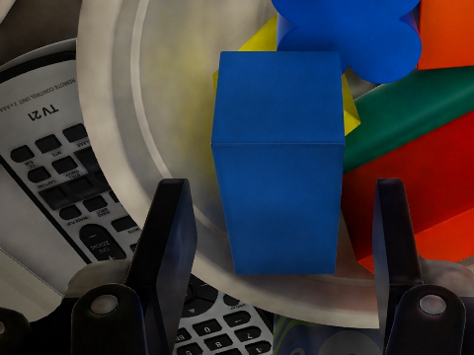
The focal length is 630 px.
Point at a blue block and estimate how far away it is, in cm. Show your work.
Pixel: (269, 150)
Edges: (214, 163), (343, 163)
Size in pixels = 343 − 214 = 129 px
True size ≈ 2.9 cm
Depth = focal length × true size ÷ size in pixels = 630 × 2.9 ÷ 129 = 14.2 cm
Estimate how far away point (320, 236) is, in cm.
16.6
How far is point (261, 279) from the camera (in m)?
0.192
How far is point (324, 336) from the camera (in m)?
0.215
